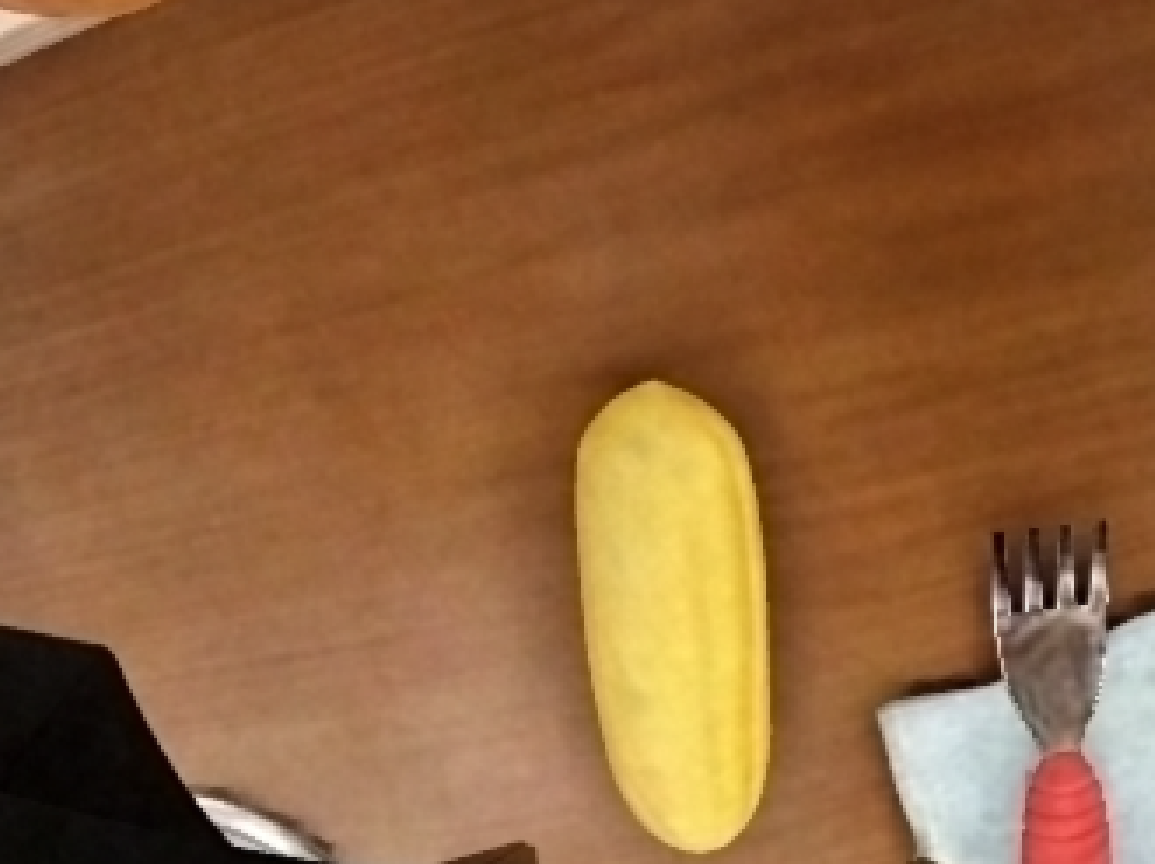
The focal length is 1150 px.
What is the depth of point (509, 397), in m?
0.22
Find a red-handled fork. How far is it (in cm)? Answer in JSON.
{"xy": [1051, 690], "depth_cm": 21.4}
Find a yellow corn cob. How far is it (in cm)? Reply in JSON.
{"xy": [677, 701], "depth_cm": 19.1}
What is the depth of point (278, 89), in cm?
21.6
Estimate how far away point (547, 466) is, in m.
0.22
